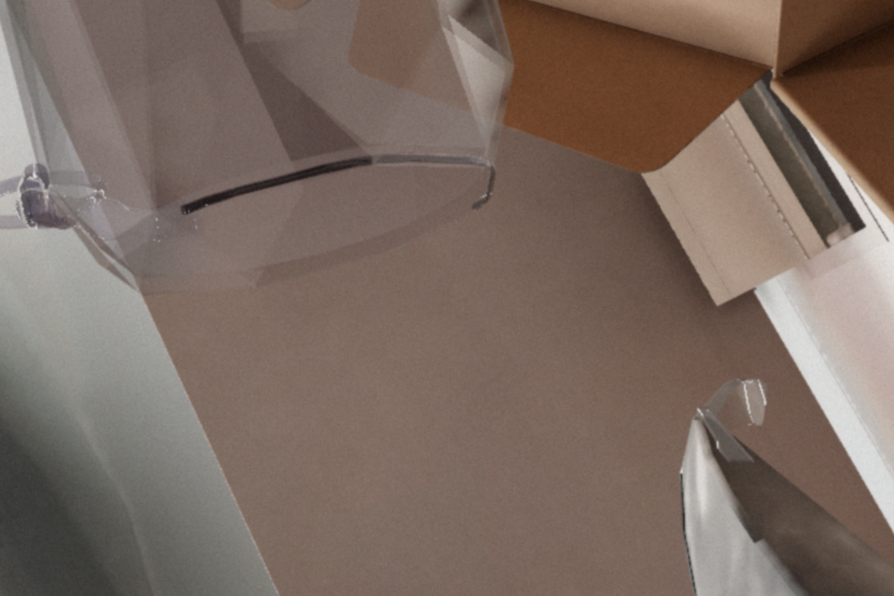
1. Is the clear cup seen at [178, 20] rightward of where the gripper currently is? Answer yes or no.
no
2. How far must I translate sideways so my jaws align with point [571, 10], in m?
right: 0.088 m
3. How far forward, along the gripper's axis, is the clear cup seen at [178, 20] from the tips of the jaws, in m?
approximately 0.035 m
